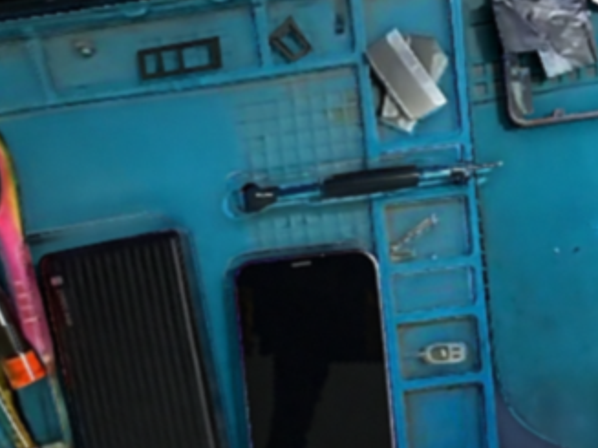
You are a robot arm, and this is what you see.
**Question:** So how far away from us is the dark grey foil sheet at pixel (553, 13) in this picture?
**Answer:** ~274 mm

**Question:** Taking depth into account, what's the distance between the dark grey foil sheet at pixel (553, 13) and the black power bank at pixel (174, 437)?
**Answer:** ~253 mm

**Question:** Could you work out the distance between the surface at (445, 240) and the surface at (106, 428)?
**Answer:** ~178 mm

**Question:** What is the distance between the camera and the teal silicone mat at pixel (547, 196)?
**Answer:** ~276 mm

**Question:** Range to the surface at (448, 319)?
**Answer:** ~275 mm

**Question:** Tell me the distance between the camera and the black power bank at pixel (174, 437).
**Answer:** ~249 mm

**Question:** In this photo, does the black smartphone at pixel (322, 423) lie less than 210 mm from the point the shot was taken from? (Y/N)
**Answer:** N

